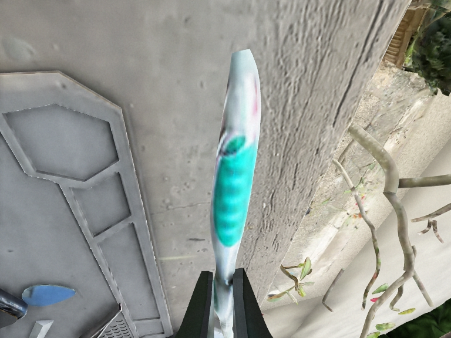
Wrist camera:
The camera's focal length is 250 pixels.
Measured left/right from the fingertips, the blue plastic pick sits 0.145 m left.
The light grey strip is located 0.218 m from the end effector's fingertips.
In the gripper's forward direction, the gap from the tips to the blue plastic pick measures 0.068 m.
